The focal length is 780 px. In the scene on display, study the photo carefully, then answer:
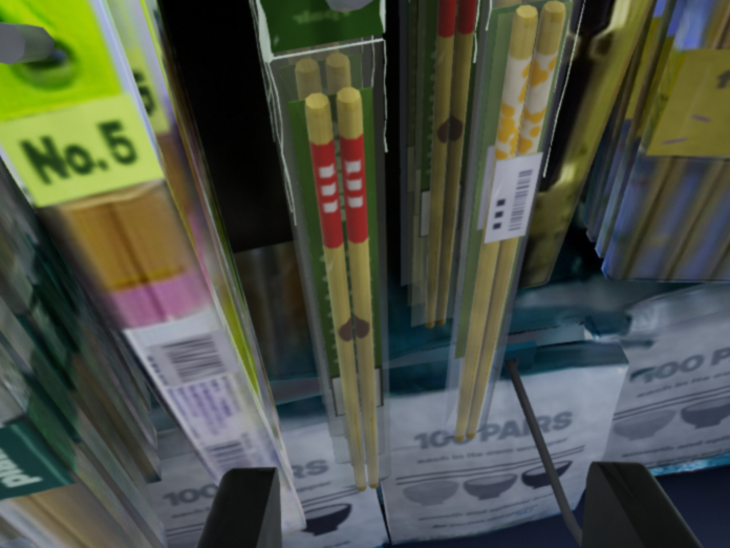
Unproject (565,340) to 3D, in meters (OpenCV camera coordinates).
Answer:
(0.133, 0.044, 0.517)

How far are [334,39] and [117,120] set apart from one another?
1.98 inches

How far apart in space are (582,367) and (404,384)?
0.359 ft

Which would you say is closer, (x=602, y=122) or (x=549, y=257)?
(x=602, y=122)

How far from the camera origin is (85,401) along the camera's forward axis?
26.5 cm

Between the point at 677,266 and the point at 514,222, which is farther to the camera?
the point at 677,266

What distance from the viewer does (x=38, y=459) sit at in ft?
0.72

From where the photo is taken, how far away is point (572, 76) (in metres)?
0.28

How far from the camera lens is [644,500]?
0.09m

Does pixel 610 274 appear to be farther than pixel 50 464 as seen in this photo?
Yes

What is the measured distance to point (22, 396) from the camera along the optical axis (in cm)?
19.9

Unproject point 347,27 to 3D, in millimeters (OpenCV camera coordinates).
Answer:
(-3, -50, 158)

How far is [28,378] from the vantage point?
214 millimetres

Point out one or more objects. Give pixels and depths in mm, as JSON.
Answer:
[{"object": "red white chopstick pack", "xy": [301, 24], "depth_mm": 155}, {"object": "green chopstick pack", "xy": [524, 4], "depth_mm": 184}]

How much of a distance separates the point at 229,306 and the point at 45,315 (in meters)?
0.07

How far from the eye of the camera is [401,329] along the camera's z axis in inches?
18.88

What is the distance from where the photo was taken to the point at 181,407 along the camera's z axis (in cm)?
21.4

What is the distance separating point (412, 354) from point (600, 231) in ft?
0.47
